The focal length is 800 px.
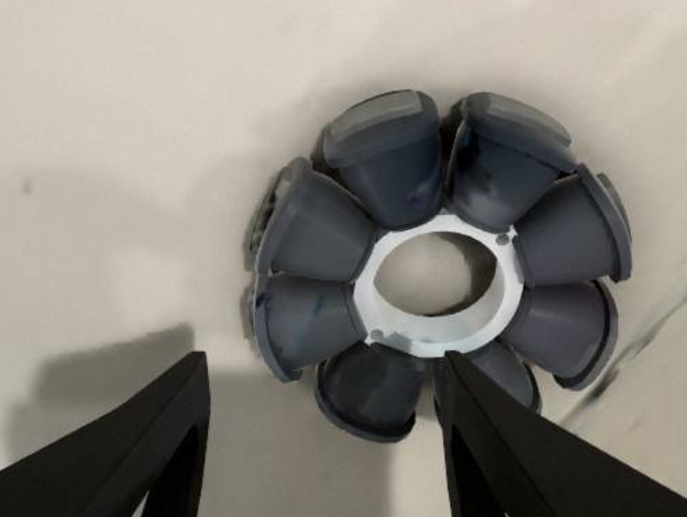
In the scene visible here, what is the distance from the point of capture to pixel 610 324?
0.597ft

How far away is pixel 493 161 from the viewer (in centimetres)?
16.4

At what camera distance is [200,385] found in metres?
0.149

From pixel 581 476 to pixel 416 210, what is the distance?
81 mm

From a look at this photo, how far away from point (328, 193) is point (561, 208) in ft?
0.165

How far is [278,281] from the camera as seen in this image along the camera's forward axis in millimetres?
188

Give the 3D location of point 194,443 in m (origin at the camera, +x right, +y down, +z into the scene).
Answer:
(-0.027, 0.034, 0.147)

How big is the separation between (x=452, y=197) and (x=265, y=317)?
0.162ft

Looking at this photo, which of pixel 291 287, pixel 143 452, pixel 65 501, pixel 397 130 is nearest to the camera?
pixel 65 501

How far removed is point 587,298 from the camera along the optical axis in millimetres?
186

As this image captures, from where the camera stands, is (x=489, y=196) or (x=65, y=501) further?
(x=489, y=196)

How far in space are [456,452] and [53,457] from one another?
7.2cm

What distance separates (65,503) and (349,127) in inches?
3.84

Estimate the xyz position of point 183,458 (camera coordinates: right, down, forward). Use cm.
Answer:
(-2.9, 3.6, 14.5)

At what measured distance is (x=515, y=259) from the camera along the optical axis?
0.588ft

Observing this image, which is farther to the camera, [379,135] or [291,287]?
[291,287]

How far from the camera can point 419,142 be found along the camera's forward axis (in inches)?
6.38

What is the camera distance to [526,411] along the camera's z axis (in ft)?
0.396

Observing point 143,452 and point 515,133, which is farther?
point 515,133

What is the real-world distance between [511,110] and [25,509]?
0.117m

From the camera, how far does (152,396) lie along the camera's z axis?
127 mm

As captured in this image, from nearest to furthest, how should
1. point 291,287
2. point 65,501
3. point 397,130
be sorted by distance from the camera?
1. point 65,501
2. point 397,130
3. point 291,287

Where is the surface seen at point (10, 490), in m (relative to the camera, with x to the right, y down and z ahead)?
(-0.039, 0.027, 0.094)
